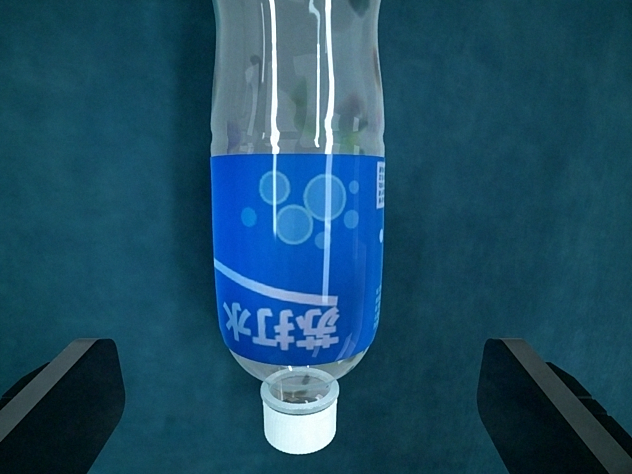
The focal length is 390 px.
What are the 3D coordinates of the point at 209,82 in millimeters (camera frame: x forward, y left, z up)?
(159, 44, 64)

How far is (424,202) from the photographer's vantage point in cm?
21.0

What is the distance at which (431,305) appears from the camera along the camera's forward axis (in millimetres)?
222

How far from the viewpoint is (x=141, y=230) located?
15.7 cm

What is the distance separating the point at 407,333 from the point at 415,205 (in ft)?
0.24

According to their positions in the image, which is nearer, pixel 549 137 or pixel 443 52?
pixel 443 52

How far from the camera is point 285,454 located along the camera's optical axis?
0.648 ft

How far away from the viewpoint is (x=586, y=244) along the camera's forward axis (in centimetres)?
26.8

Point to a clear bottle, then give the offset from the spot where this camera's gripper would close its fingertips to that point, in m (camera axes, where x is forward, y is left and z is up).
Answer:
(294,67), offset (0.014, 0.002, 0.079)

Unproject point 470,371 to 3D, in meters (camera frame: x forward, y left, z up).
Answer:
(0.241, -0.096, -0.084)

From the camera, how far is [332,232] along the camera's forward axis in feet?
0.39

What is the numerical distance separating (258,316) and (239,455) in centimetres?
10.5

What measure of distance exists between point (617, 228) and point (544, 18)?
0.16m

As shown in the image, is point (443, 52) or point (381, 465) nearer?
point (443, 52)

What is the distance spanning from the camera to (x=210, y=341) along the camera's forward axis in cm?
17.4

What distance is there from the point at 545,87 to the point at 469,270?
0.12 meters

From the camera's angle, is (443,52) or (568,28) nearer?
(443,52)

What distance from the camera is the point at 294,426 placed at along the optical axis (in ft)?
0.48
